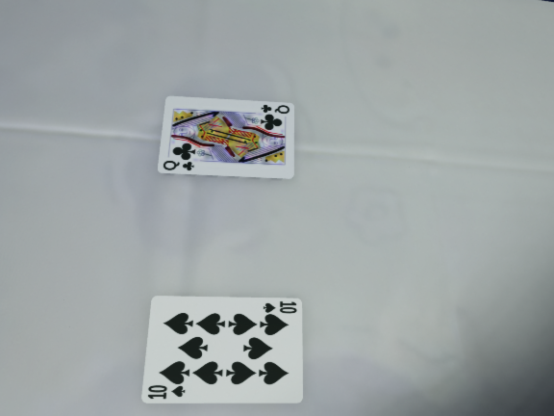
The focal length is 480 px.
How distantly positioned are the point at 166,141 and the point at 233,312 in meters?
0.12

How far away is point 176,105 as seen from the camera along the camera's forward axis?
0.32 m

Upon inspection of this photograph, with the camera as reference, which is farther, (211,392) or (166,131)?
(166,131)

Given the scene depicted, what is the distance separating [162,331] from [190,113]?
0.14 m

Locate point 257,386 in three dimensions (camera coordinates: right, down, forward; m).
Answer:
(-0.011, 0.097, 0.262)

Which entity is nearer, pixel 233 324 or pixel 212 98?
pixel 233 324

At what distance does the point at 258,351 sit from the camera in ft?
0.88

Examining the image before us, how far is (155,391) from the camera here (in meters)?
0.26

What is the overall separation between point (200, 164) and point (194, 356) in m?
0.12

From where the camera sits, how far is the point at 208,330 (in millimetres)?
270

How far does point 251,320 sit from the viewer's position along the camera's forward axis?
0.899 feet

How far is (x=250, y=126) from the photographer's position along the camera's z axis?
319mm

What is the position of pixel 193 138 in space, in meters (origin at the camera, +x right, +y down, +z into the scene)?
(-0.054, -0.045, 0.313)

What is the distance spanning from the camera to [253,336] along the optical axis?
10.67 inches

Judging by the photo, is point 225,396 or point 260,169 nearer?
point 225,396

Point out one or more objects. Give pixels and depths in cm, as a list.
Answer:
- queen playing card (205, 134): 31.4 cm

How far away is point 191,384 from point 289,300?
7.0cm

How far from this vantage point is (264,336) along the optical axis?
0.890 feet
